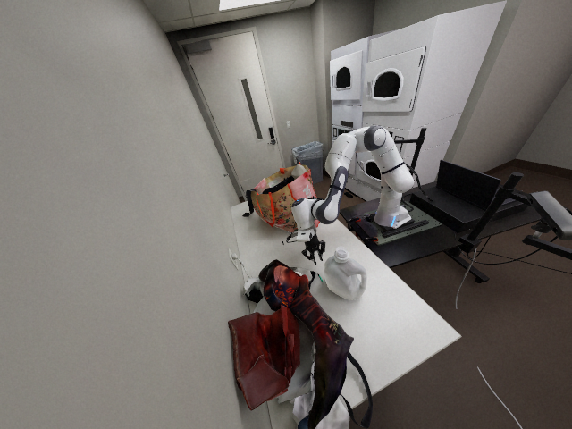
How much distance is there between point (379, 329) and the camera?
70.1 centimetres

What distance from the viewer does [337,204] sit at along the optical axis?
722mm

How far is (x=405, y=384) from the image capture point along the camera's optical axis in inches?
46.29

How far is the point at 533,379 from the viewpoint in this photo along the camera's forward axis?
1.089m

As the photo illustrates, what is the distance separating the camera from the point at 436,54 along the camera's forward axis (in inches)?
52.92

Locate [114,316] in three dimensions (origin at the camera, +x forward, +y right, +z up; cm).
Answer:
(21.2, -21.6, -12.9)

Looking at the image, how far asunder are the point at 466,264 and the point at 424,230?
1058 millimetres

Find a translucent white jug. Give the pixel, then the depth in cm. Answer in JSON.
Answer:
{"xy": [346, 269], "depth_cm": 68.2}

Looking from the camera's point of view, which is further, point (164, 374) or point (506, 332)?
point (506, 332)

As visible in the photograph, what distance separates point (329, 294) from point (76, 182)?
0.917 meters

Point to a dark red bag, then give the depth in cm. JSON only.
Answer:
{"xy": [255, 345], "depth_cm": 52.2}

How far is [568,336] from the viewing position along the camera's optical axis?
120.1 centimetres

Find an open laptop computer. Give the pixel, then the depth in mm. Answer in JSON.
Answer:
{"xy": [449, 176], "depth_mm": 1127}

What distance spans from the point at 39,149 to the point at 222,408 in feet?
1.748

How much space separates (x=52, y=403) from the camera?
13.8 cm

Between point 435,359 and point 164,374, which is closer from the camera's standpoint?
point 164,374

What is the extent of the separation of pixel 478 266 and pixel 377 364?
74.80 inches

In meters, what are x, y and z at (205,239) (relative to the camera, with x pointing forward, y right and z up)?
(0.633, -0.306, -0.093)

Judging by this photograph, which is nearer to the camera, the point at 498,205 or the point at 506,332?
the point at 498,205

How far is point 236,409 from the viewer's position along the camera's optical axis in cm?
39.7
